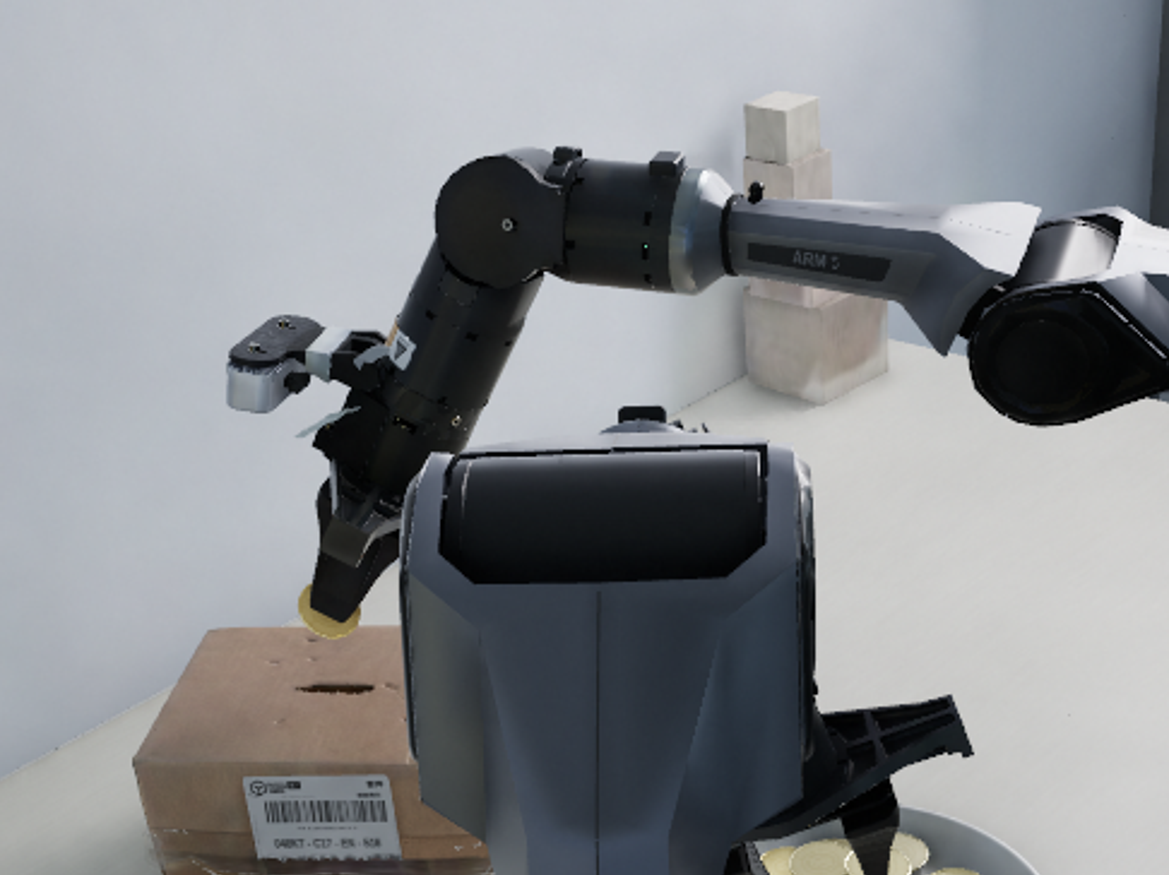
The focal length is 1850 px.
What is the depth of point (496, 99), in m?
1.260
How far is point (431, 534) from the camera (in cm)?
42.7
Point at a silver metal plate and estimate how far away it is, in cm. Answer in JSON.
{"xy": [1001, 861], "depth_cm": 94.5}
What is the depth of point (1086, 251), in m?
0.780
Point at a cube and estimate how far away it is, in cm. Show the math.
Location: (782, 133)
Opposite edges: (746, 127), (819, 127)
Size in pixels = 819 - 746 = 73 px
Real size ≈ 5.6 cm
Distance = focal length * real size / size in pixels = 1850 * 5.6 / 73 = 141.9 cm
